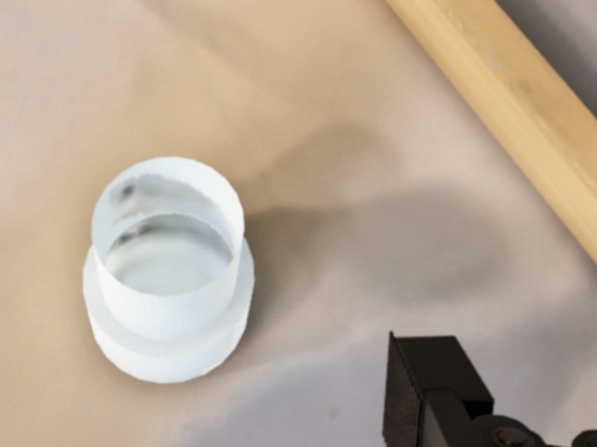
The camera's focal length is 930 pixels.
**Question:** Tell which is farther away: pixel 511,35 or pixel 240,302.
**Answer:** pixel 511,35

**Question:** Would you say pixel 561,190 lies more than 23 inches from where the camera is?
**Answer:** no

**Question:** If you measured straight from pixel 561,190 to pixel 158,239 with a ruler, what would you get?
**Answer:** ~3.9 inches

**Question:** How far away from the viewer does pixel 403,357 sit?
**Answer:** ~4.8 inches

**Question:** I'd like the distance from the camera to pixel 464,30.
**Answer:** ~9.4 inches

